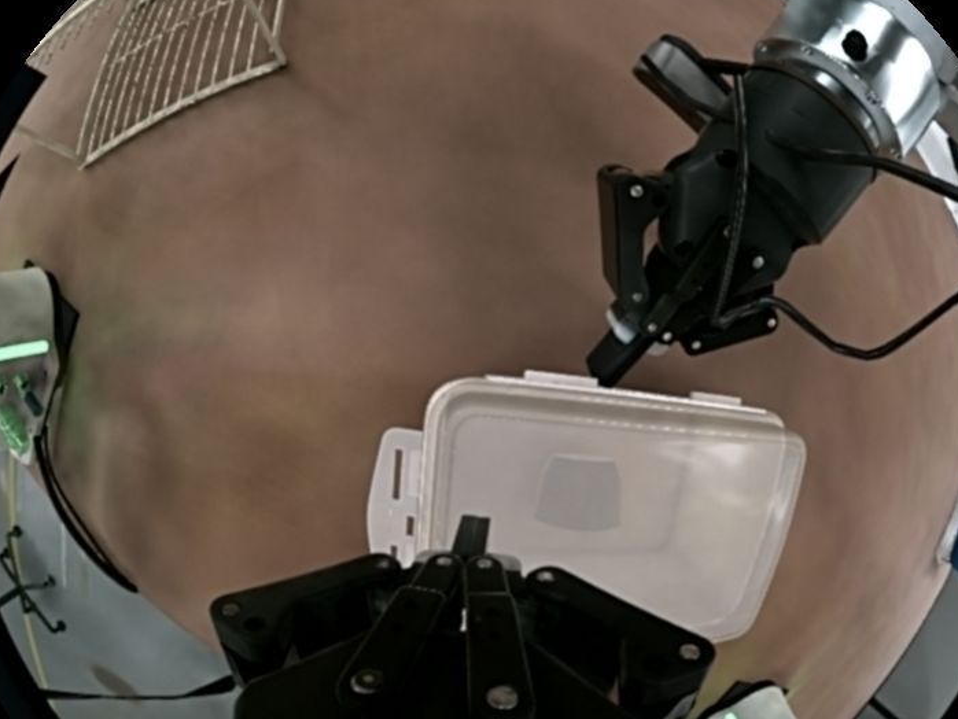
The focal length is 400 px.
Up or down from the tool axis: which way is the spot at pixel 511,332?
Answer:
up
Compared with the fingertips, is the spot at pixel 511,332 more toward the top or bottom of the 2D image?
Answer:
Top.
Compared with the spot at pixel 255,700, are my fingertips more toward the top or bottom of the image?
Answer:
Top.
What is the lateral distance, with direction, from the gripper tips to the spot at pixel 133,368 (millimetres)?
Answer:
left: 323
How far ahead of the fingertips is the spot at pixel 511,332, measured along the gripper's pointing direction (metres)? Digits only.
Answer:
0.139
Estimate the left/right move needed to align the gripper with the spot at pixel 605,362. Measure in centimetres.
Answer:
right: 6.2
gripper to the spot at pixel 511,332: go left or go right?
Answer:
right
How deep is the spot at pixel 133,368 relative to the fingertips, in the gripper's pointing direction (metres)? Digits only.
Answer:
0.092
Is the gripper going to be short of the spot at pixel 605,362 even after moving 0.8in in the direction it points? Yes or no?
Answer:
Yes.
